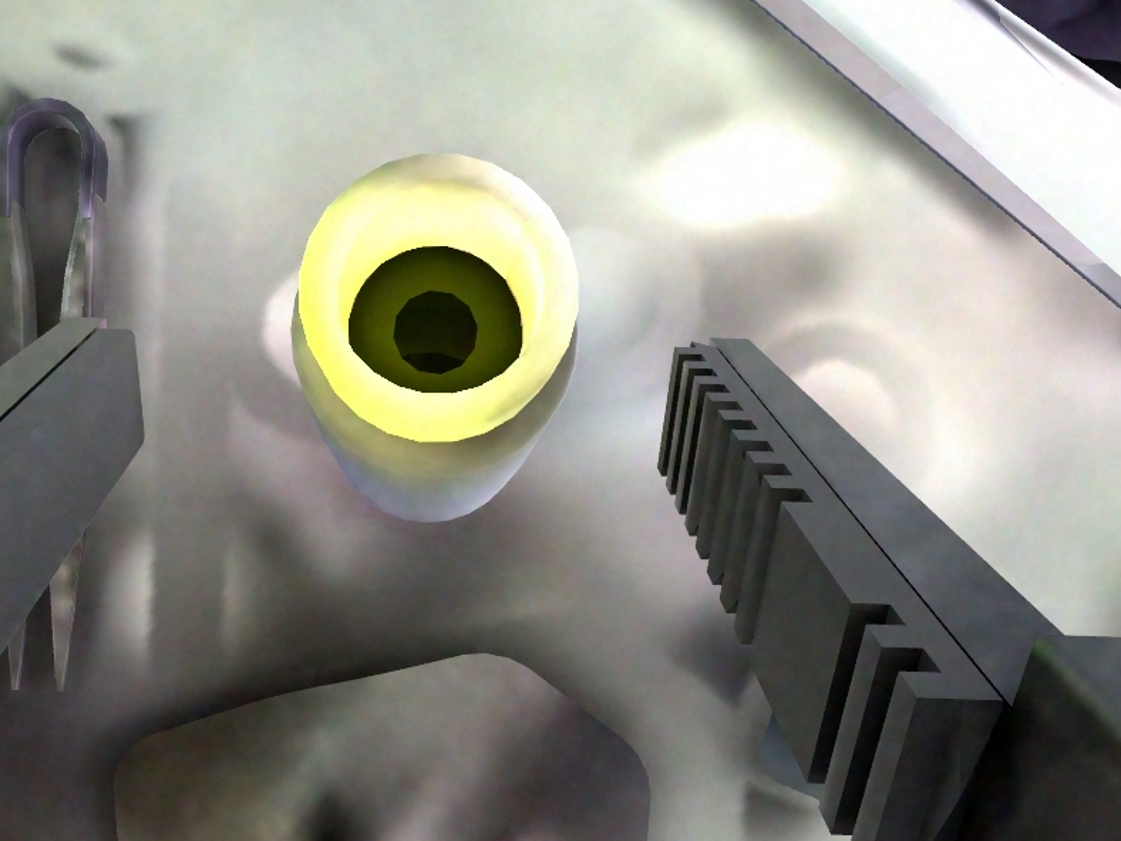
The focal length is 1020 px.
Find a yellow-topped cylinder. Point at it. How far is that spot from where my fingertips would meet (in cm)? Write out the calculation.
Where the fingertips would meet: pixel (405, 394), depth ≈ 9.6 cm
Yellow-topped cylinder: pixel (379, 283), depth ≈ 11.0 cm
Ahead = object depth - fingertip depth = 11.0 - 9.6 = 1.4 cm
Right of the fingertips ≈ -0.3 cm
Down from the fingertips ≈ -1.3 cm
Total distance = √(ahead² + right² + down²) = √(1.4² + (-0.3)² + (-1.3)²) = 1.9 cm
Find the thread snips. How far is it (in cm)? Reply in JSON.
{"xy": [81, 300], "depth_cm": 19.7}
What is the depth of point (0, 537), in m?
0.07
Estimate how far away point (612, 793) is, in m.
0.18
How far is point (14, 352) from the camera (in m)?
0.20
